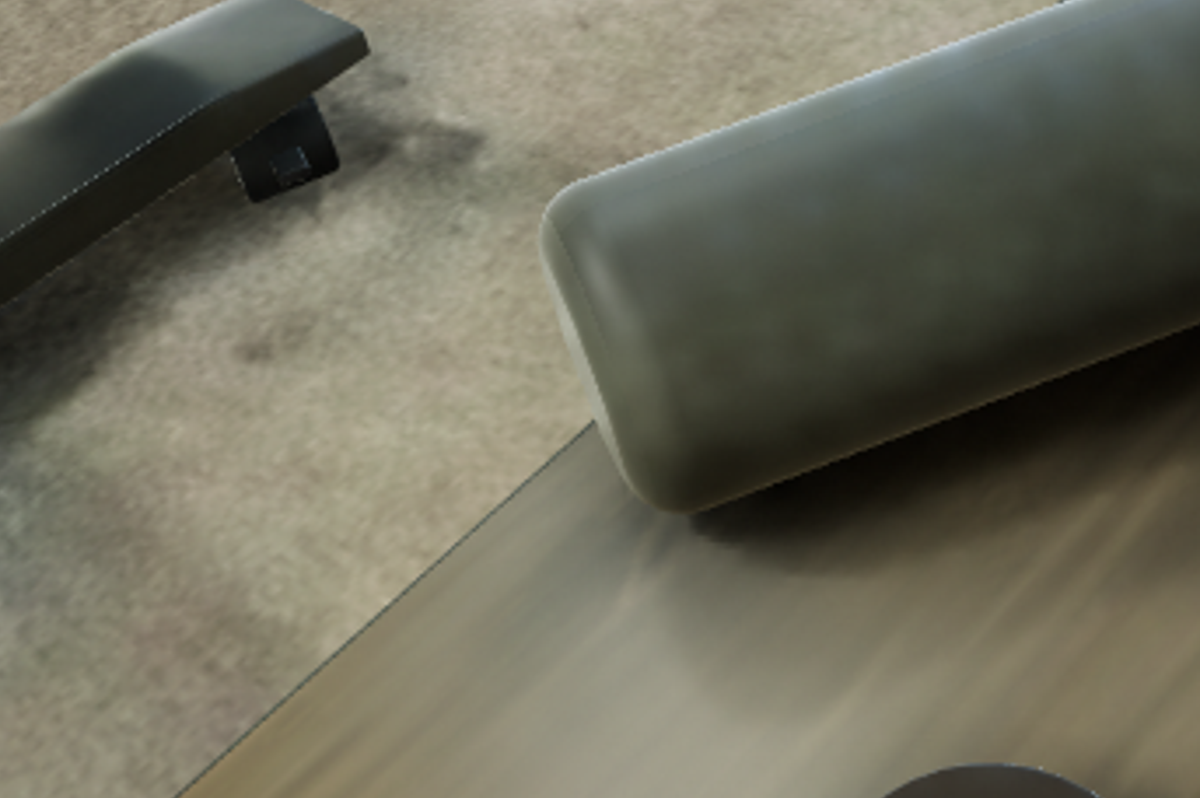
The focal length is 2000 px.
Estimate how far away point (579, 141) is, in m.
0.824
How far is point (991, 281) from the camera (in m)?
0.149
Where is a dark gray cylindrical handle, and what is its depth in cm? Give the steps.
Location: (858, 250)
Endpoints: (1043, 10), (1165, 335)
Size in the image = sqrt((1165 - 1043)^2 + (335 - 10)^2) = 347 px
Actual size: about 2.7 cm
Depth = focal length * actual size / size in the image = 2000 * 2.7 / 347 = 15.6 cm
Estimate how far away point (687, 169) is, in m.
0.155
